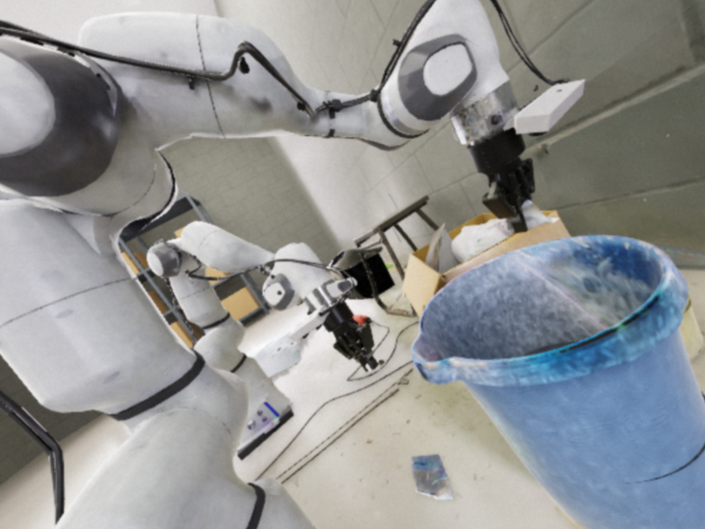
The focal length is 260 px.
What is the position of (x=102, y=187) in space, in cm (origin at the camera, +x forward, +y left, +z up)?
(23.4, 21.6, 6.6)

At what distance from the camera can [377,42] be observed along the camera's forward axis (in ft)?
3.372

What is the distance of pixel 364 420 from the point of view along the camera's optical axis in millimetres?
704

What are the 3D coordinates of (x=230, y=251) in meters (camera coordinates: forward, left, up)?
(0.715, 0.328, 0.032)

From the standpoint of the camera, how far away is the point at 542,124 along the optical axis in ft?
1.029

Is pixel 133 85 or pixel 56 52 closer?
pixel 56 52

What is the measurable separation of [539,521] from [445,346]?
0.257 m

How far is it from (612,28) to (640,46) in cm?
6.2

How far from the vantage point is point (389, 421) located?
651 millimetres

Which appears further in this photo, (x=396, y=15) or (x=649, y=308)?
(x=396, y=15)

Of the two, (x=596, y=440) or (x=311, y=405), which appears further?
(x=311, y=405)

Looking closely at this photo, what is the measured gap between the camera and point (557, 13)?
54.8 cm

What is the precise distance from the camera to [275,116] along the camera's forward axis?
0.999ft

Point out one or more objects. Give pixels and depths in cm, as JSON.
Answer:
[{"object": "blue bucket", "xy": [640, 425], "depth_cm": 22.9}]

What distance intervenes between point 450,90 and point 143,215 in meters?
0.406

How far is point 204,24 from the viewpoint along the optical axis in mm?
255

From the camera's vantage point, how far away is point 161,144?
29.5 cm

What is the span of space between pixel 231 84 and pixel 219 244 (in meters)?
0.516
